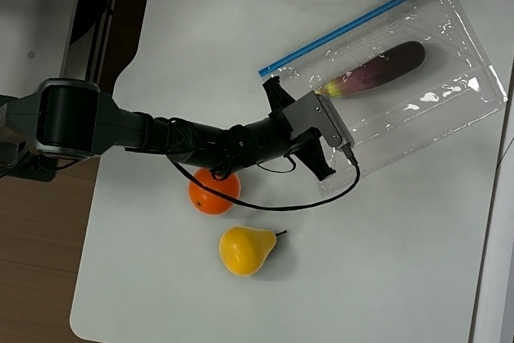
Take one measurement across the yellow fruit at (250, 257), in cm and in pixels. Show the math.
True size ≈ 6.8 cm
Opposite edges: (249, 274), (253, 228)
Size in pixels = √((253 - 249)² + (274 - 228)²) = 46 px
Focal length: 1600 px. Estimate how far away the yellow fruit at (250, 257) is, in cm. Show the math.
Distance from the camera = focal length × true size / size in pixels = 1600 × 6.8 / 46 = 236.5 cm
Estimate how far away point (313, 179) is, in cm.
242.3
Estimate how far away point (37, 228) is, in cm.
317.5
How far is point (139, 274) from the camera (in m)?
2.413
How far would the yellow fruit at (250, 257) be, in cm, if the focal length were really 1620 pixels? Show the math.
Distance from the camera = focal length × true size / size in pixels = 1620 × 6.8 / 46 = 239.5 cm
